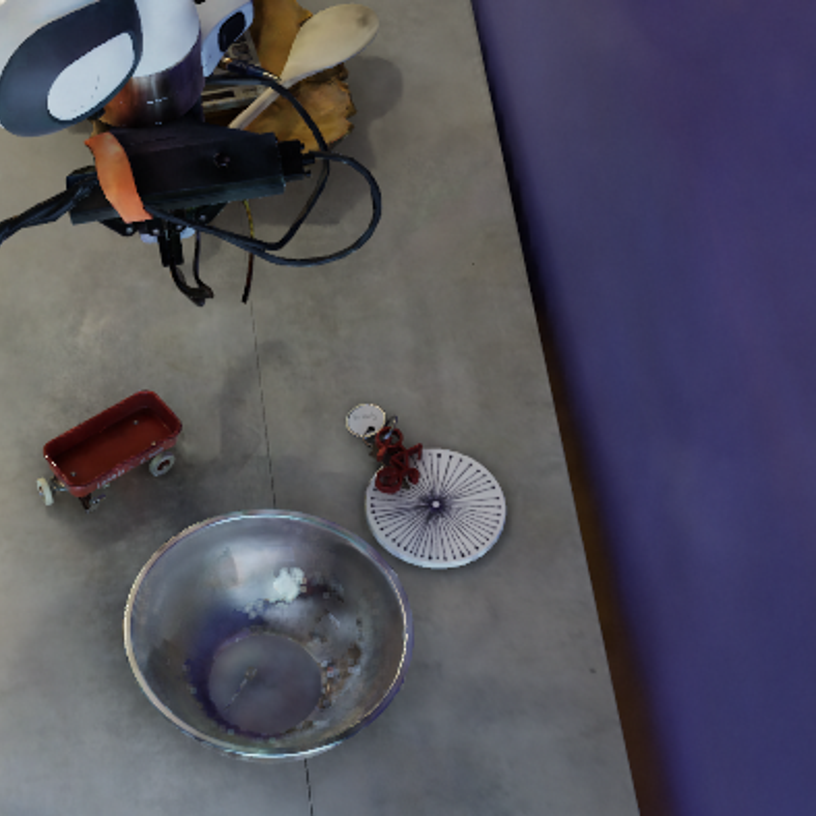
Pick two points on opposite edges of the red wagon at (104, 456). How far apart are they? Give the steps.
Actual size ~ 11.7 cm
Endpoints: (39, 492), (177, 417)
Size in pixels = sqrt((177 - 39)**2 + (492 - 417)**2) = 157 px
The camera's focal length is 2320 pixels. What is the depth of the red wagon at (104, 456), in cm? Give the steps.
Distance = focal length * actual size / size in pixels = 2320 * 11.7 / 157 = 172.9 cm
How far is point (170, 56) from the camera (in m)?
1.486
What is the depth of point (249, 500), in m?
1.734
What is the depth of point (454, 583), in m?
1.689
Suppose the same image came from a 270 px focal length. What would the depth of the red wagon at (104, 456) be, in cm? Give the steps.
Distance = focal length * actual size / size in pixels = 270 * 11.7 / 157 = 20.1 cm
